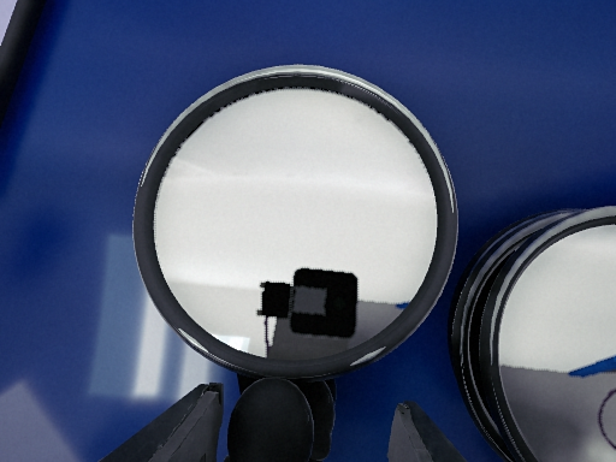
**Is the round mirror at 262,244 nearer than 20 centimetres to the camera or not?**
yes

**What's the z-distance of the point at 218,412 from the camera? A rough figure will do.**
It's about 9 centimetres away.

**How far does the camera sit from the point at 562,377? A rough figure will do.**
I'd say 10 centimetres.

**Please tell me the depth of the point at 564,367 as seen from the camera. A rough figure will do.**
Around 10 centimetres.

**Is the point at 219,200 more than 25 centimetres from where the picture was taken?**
no

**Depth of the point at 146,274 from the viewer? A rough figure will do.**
Somewhere near 10 centimetres.

